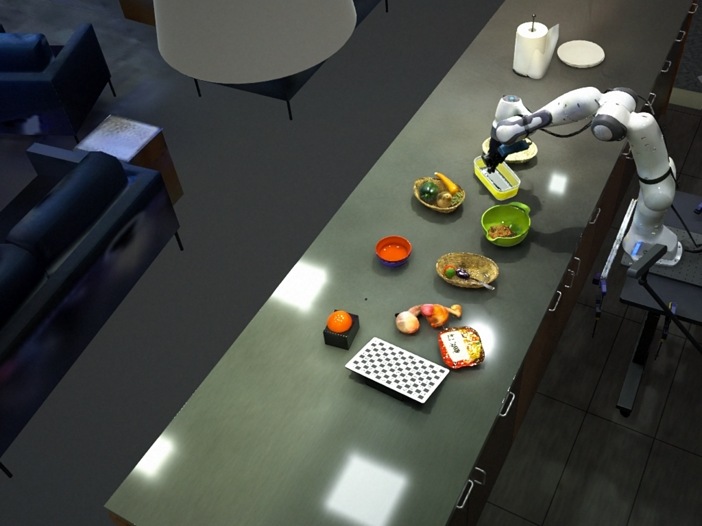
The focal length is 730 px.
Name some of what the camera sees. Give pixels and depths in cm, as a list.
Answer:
- food packet (465, 341): 254.7 cm
- white paper towel roll (533, 45): 351.4 cm
- orange bowl (397, 252): 289.8 cm
- black box (345, 332): 257.2 cm
- yellow plastic container (505, 178): 314.5 cm
- tan basket (475, 268): 281.0 cm

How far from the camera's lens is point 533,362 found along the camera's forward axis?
2.97 m

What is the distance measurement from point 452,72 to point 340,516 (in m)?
2.38

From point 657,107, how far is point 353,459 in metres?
3.04

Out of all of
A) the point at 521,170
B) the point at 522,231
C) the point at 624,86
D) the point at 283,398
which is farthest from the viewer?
the point at 624,86

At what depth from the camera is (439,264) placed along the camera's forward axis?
2.80m

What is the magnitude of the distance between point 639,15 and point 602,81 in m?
0.67

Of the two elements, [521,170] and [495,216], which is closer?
[495,216]

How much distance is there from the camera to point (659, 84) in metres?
3.94

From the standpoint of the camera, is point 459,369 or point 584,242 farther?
point 584,242

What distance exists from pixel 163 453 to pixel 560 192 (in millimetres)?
1879

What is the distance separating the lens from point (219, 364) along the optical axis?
103.21 inches

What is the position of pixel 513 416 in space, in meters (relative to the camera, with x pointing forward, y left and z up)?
(2.935, -0.650, -0.617)

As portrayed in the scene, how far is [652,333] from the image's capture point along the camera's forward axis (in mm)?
3256

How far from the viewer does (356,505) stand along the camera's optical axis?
222.3 cm

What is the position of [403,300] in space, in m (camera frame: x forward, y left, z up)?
(2.749, -0.197, -0.140)

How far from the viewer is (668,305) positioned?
8.954 ft

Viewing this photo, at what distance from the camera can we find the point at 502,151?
114.37 inches
